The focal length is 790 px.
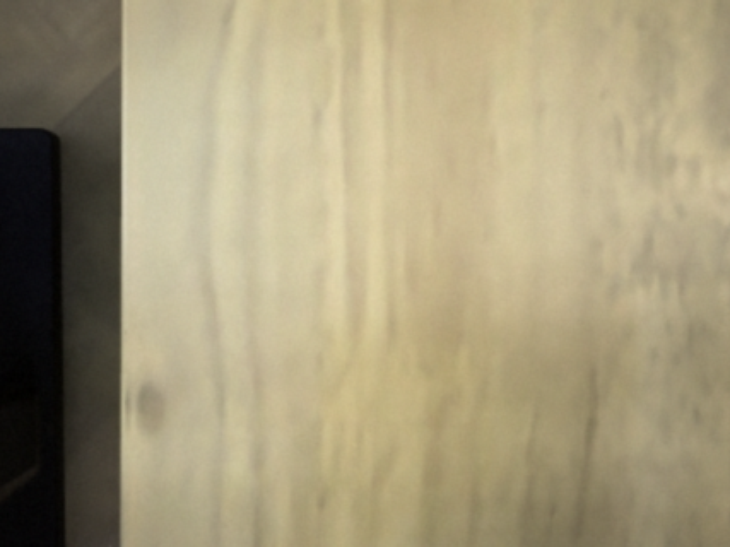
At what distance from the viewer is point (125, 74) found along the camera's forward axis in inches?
5.67

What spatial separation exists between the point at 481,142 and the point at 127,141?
0.211ft

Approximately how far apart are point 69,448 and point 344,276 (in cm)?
78.8

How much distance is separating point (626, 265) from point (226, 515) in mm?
86

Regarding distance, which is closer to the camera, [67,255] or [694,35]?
[694,35]

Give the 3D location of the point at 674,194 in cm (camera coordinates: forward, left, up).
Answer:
(14.3, -5.7, 1.5)

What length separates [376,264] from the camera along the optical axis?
0.144m

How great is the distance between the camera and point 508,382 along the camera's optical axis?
0.144 metres

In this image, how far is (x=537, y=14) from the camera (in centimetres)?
14.3

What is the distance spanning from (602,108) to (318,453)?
8.2 cm

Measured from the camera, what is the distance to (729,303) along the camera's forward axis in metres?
0.143

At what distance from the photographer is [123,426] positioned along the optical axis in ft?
0.476

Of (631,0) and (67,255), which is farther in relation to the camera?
(67,255)

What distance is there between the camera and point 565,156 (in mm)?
143

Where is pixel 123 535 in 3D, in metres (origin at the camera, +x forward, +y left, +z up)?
(0.145, 0.044, -0.048)

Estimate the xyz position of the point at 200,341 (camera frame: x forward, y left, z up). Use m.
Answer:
(0.145, 0.030, -0.012)

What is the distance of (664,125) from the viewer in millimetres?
143

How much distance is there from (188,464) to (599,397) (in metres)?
0.076

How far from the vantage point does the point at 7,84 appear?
2.757 feet

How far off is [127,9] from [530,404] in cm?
10.3
